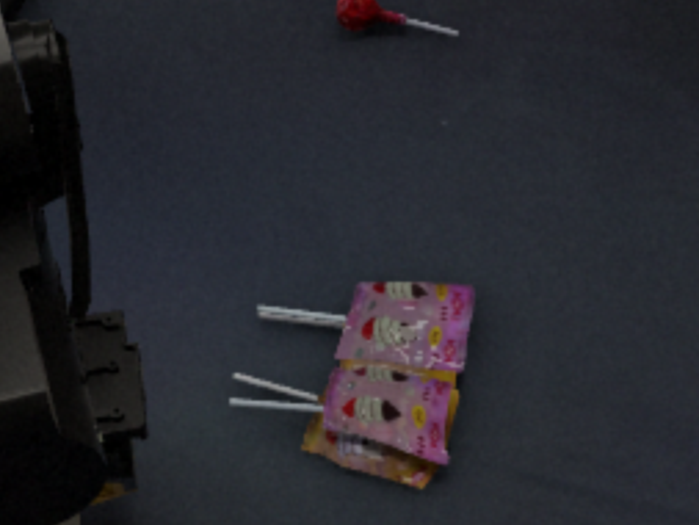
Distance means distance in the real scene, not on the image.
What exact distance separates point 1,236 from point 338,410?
25.7cm

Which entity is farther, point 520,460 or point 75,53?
point 75,53

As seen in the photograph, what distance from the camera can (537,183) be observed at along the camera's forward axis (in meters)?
0.732

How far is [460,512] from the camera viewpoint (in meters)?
0.592

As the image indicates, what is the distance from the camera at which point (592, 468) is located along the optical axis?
60.8 centimetres

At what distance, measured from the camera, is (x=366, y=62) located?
805 millimetres

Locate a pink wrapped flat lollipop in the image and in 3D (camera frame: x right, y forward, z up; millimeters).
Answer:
(418,407), at (33, 613, -70)

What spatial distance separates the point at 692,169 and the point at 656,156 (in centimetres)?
2.2

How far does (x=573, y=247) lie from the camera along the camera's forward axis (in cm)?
70.0

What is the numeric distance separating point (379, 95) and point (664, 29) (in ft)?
0.621

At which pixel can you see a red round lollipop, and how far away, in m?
(349, 4), 0.805 m

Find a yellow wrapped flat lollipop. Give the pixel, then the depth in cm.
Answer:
(332,446), 60.9 cm

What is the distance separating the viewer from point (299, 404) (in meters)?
0.610

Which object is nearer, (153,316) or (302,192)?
(153,316)

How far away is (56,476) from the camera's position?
14.99 inches

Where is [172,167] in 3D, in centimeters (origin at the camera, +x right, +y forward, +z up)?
(-10.5, 74.5, 5.7)

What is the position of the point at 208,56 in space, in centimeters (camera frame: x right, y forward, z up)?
(-9.1, 81.1, 13.3)

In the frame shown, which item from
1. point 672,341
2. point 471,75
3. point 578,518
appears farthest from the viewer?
point 471,75

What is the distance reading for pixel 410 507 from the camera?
0.594 metres

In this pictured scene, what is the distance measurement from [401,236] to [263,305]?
0.294 ft
